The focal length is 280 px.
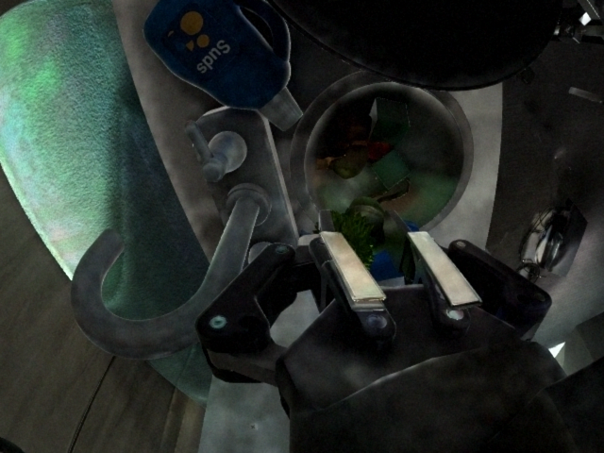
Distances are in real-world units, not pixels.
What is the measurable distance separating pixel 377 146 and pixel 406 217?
0.252 feet

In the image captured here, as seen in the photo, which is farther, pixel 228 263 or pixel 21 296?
pixel 21 296

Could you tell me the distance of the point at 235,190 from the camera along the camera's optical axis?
21.2 centimetres

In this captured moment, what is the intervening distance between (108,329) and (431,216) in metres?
0.267

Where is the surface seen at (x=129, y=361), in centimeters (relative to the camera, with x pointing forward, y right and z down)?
(53.8, -41.4, 32.5)

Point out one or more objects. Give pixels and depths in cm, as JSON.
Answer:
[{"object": "green cube", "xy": [390, 166], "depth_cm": 26.1}, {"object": "dark green block", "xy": [394, 128], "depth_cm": 22.7}]

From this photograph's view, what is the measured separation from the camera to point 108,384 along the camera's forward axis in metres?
0.452

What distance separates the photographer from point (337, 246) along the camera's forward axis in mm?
110

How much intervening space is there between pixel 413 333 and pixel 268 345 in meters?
0.045

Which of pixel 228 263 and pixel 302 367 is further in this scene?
pixel 228 263

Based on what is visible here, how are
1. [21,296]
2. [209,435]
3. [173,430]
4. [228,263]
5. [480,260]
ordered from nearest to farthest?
[480,260] < [228,263] < [209,435] < [21,296] < [173,430]

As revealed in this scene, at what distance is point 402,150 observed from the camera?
27.6cm

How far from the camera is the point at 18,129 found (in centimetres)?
26.5

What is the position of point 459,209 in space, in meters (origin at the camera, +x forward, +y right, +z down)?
(0.247, 0.153, -0.017)

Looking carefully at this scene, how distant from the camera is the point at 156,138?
0.210 meters

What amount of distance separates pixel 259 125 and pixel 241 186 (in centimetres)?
5.0

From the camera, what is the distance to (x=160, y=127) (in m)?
0.205

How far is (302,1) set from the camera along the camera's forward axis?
120mm
